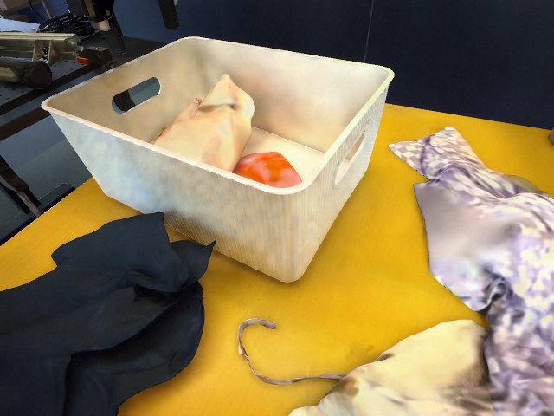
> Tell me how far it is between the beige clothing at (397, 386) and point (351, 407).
Approx. 4.5 cm.
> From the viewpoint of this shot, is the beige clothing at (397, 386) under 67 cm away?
Yes.
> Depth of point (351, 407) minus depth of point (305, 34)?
Approx. -178.6 cm.
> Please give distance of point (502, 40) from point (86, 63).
Approx. 195.8 cm.
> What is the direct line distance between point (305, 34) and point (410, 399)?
Approx. 221.7 cm.
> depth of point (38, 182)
Approx. 184.5 cm.
